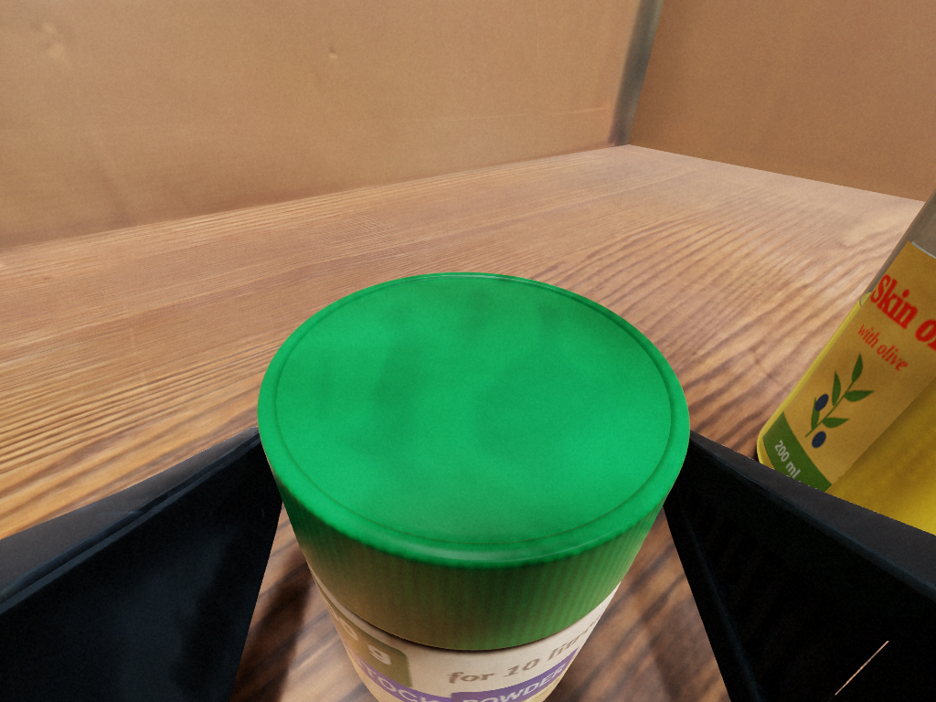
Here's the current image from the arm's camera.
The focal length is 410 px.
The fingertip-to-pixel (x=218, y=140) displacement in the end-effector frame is 20.0 cm left, 5.7 cm up and 30.6 cm forward.
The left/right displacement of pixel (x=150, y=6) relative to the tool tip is 20.9 cm left.
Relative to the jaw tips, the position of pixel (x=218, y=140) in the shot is higher.
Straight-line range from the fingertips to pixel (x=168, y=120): 36.8 cm.
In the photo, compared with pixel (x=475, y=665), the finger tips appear higher.
